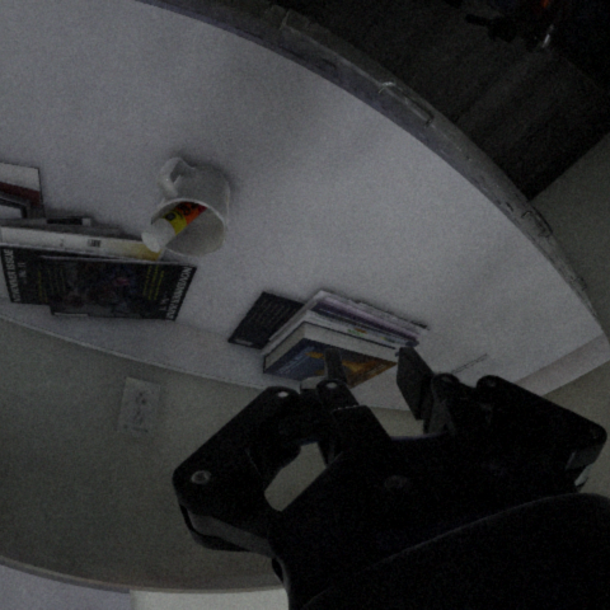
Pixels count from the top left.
how far up or down should you move the gripper, in its own frame, to line up on pixel column 132, row 134?
Answer:
Shift 19.6 cm up to line up.
Is the gripper going to be short of pixel column 132, row 134 even after moving 10 cm in the direction it points?
Answer:
yes
If I want the jaws centered on pixel column 416, row 250 vertically in the wrist view, how far up or down do I go?
Answer:
Offset is 2.7 cm up.
Does the end effector have to travel left to line up with pixel column 200, row 38?
Answer:
yes
